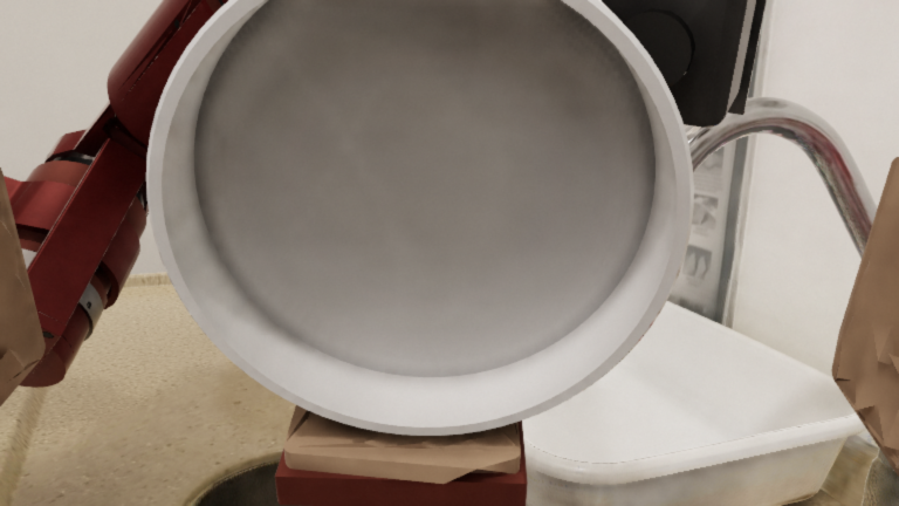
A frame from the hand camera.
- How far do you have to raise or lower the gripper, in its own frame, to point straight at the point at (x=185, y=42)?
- Down: 1.9 in.
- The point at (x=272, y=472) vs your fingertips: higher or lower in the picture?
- Lower.
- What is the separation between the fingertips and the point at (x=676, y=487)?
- ~15.3 in.
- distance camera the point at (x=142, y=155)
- ~17.6 in.
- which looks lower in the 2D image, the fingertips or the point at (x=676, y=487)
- The point at (x=676, y=487).
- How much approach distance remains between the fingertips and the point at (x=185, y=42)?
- ~11.7 in.
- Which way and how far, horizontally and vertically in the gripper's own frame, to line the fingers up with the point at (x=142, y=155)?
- Left: 7.3 in, down: 4.9 in.
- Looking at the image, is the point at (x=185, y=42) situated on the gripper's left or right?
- Left.
